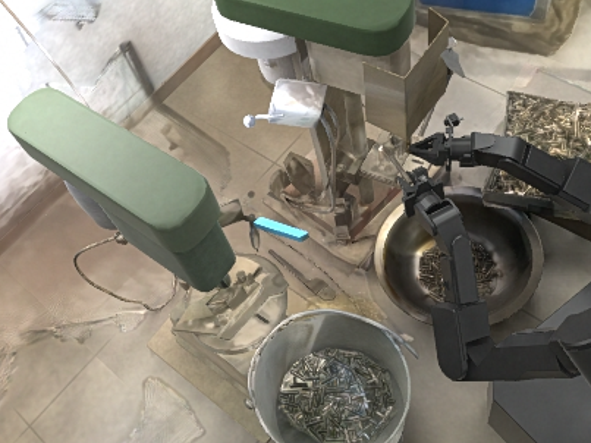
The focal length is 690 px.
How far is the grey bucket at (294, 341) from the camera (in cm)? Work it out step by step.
Actual span: about 42.9 cm
Edges: (249, 369), (407, 411)
Apparent span = sqrt((407 - 249)^2 + (411 - 369)^2) = 163 px
Depth = focal length * actual span / apparent span = 690 * 42.9 / 163 = 181.6 cm
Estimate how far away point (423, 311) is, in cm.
199.5
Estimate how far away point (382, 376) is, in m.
1.81
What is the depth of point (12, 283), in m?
2.48
